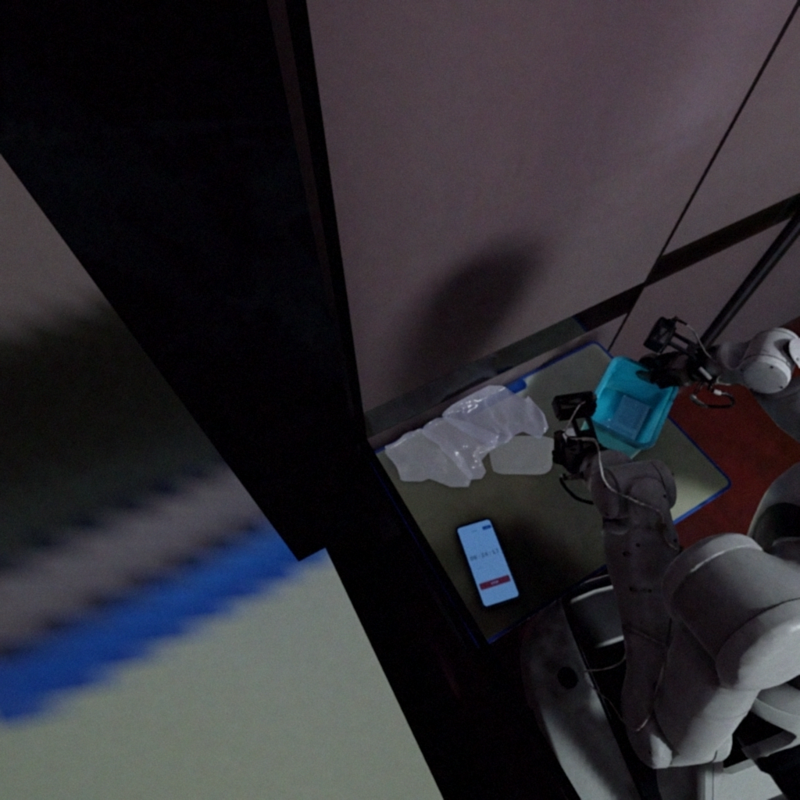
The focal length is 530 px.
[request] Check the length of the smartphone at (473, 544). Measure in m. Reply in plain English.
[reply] That's around 0.166 meters.
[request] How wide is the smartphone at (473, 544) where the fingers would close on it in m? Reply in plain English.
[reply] 0.080 meters or so.
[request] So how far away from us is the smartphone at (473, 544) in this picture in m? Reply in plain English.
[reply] Approximately 1.062 meters.
